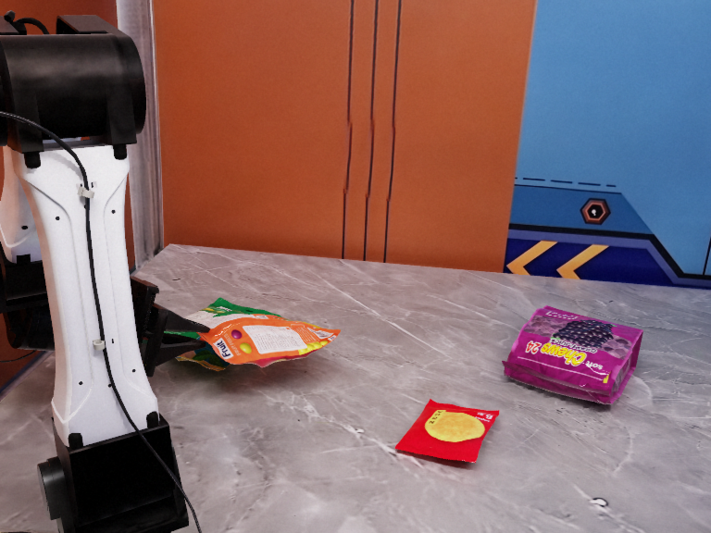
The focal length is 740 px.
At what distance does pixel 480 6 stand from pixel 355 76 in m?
0.21

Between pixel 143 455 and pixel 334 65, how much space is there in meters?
0.81

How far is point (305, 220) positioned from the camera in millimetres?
1276

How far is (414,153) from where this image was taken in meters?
1.21

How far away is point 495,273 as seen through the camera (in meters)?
1.24

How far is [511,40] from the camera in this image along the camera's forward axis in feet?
3.70

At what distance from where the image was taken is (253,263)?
4.036 feet

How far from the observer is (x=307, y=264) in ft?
4.07

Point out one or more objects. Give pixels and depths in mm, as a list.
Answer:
- small red snack packet (454, 433): 760 mm
- purple snack bag (584, 351): 851 mm
- orange snack bag (248, 337): 808 mm

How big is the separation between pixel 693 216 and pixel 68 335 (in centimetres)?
102.8

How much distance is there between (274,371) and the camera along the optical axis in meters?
0.91

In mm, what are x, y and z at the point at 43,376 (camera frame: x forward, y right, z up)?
(880, -370, -130)

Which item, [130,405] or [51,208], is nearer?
[51,208]

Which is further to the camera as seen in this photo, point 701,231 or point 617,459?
point 701,231

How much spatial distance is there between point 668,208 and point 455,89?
0.39 m

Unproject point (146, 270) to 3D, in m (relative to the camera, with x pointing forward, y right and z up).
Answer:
(1.180, -0.331, -0.007)

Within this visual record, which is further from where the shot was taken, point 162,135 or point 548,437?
point 162,135

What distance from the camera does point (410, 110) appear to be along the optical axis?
1.19m
